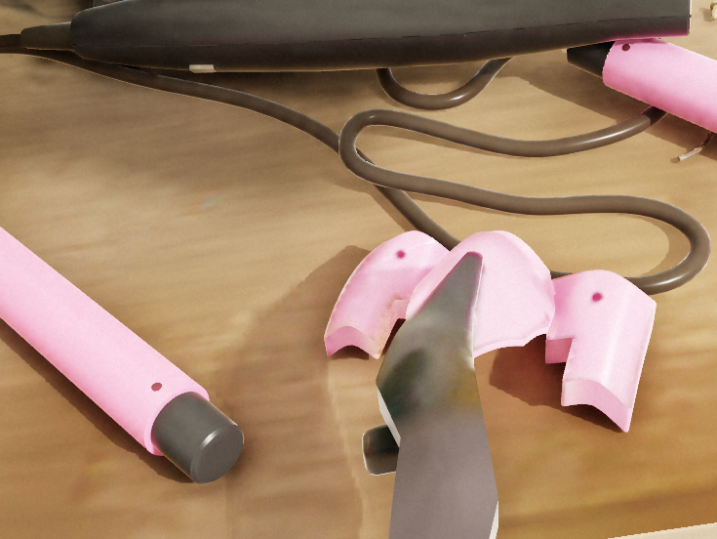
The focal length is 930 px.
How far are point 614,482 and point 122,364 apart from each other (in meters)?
0.12

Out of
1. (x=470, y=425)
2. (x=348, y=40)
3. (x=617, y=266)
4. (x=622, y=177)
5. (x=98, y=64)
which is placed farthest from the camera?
(x=98, y=64)

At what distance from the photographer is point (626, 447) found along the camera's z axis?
0.21 m

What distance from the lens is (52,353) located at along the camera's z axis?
0.23m

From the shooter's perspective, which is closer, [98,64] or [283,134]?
[283,134]

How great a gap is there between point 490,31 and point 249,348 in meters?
0.12

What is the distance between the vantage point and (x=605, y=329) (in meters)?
0.21

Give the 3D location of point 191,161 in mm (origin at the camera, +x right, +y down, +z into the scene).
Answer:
(-55, -35, 305)

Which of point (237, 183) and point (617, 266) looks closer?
point (617, 266)

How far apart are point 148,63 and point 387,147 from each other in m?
0.10

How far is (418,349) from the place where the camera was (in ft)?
0.60

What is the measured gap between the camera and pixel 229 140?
311 millimetres

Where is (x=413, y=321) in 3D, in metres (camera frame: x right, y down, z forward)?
(0.011, 0.011, 0.190)

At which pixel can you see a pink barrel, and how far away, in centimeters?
(85, 327), 22.9 centimeters

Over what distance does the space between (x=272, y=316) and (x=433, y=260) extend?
0.05 meters

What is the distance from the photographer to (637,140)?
288 mm

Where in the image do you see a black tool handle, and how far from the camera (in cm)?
(515, 19), 28.2 cm

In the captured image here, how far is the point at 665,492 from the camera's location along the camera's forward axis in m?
0.20

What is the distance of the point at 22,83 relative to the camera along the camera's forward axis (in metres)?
0.35
